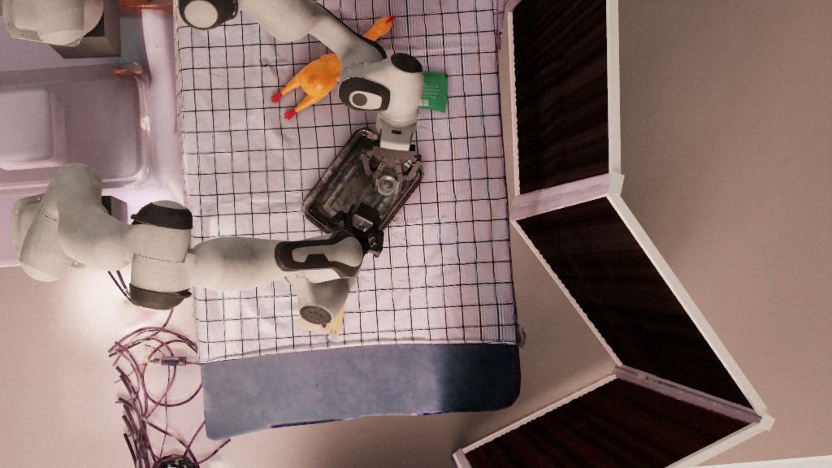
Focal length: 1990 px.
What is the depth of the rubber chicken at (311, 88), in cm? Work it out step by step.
Physical span ≈ 7.9 cm
Endpoints: (299, 72), (320, 99)
Apparent span = √((320 − 299)² + (99 − 72)²) = 34 px
Depth = focal length × physical span ÷ apparent span = 1990 × 7.9 ÷ 34 = 462.4 cm
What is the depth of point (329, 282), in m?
4.212
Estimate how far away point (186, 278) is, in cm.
390.4
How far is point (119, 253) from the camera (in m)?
3.890
